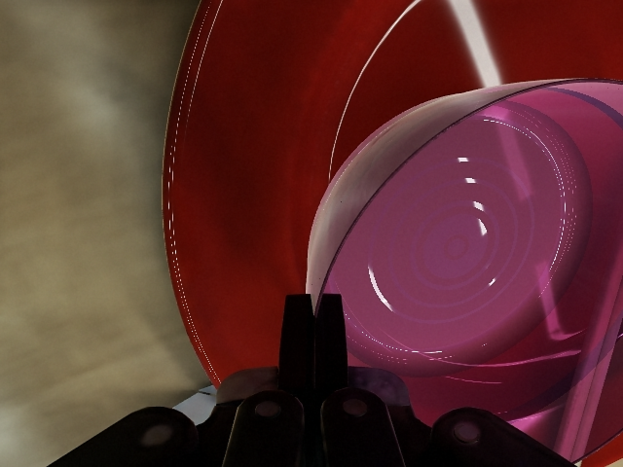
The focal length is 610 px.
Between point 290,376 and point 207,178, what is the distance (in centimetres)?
5.9

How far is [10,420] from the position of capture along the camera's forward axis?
19.2 cm

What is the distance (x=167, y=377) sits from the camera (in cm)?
20.2

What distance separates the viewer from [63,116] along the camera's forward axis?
6.27 inches

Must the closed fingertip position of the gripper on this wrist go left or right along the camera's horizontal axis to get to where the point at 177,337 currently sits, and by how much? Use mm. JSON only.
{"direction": "left", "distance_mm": 44}

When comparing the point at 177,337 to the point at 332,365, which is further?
the point at 177,337

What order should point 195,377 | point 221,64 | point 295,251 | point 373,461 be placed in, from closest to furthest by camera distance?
point 373,461, point 221,64, point 295,251, point 195,377

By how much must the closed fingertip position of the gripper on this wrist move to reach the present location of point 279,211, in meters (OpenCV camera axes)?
(-0.009, -0.029, 0.019)

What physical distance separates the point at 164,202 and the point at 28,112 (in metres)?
0.04

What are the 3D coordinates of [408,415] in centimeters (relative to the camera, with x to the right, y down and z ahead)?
(1.8, 3.3, 11.1)

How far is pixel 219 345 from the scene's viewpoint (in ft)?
0.57

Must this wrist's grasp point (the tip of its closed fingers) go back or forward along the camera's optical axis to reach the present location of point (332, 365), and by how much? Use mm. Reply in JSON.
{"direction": "back", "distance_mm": 30}

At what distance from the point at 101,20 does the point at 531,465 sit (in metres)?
0.14

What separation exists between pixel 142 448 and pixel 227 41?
8.9 centimetres

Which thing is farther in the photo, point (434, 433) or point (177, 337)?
point (177, 337)

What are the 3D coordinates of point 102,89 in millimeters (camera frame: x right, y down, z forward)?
(-55, -38, 159)

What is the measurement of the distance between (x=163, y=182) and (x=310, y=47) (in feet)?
0.16

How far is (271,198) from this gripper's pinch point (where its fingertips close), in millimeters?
38

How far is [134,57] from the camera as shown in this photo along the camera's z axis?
15.8cm

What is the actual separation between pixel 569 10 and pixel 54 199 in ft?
0.53

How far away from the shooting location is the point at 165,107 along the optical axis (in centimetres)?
16.6

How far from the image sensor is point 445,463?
0.10 meters

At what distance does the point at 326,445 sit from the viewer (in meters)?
0.10

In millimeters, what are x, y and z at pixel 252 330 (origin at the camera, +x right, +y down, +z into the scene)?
(-17, 28, 178)

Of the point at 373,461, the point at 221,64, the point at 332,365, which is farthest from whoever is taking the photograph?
the point at 221,64

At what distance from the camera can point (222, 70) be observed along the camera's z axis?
0.14m

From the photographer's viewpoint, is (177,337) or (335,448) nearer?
(335,448)
